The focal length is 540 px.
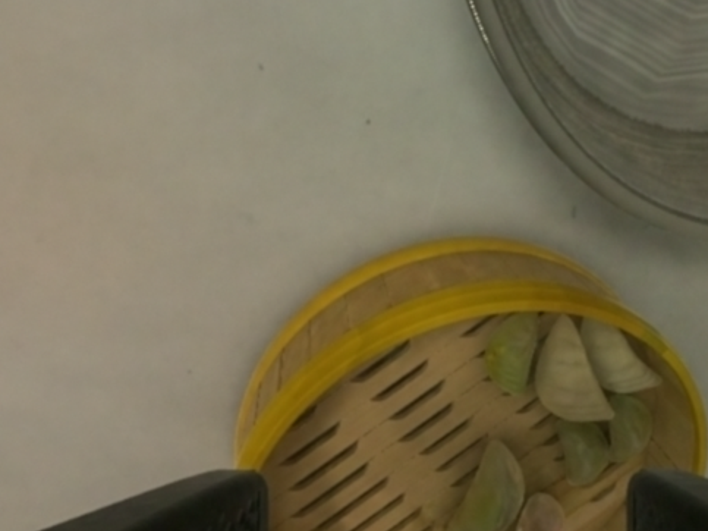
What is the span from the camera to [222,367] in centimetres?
26.8

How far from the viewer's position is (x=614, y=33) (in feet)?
0.705

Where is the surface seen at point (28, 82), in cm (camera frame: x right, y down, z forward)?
(-10.9, -6.5, 21.9)

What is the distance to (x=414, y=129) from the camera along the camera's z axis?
9.05 inches

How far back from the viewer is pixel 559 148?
0.161m

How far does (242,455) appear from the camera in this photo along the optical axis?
215 mm

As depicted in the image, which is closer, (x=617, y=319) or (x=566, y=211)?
(x=617, y=319)

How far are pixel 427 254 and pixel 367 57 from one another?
8.5cm

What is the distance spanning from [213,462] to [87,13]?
201 mm

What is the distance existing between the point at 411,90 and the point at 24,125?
14.2cm

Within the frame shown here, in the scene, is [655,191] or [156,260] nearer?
[655,191]

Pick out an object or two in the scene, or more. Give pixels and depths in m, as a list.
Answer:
- pink dumpling (540, 528): 0.259 m
- white dumpling (568, 374): 0.226 m
- pale green dumpling (478, 525): 0.255 m

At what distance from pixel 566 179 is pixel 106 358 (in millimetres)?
220

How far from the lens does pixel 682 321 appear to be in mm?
277

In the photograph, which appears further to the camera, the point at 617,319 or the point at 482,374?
the point at 482,374

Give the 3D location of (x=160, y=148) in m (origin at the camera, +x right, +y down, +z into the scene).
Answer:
(-0.069, -0.046, 0.229)

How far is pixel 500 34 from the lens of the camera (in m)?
0.148

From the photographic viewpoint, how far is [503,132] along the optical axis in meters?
0.232
